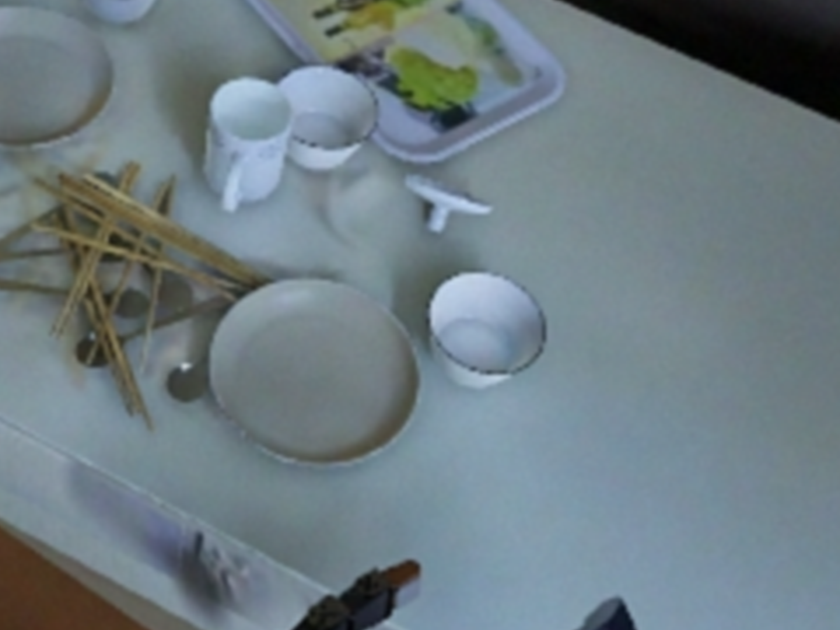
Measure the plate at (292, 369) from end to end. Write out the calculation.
True size ≈ 19.3 cm
Endpoints: (210, 371), (420, 371)
Size in pixels = 420 - 210 = 210 px
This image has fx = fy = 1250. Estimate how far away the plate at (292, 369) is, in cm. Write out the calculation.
Depth = focal length × true size / size in pixels = 1250 × 19.3 / 210 = 114.9 cm
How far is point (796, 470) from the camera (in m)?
1.167
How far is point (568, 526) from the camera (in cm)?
110.7
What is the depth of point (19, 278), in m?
1.180
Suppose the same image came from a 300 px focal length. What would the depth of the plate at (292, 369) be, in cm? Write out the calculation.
Depth = focal length × true size / size in pixels = 300 × 19.3 / 210 = 27.6 cm
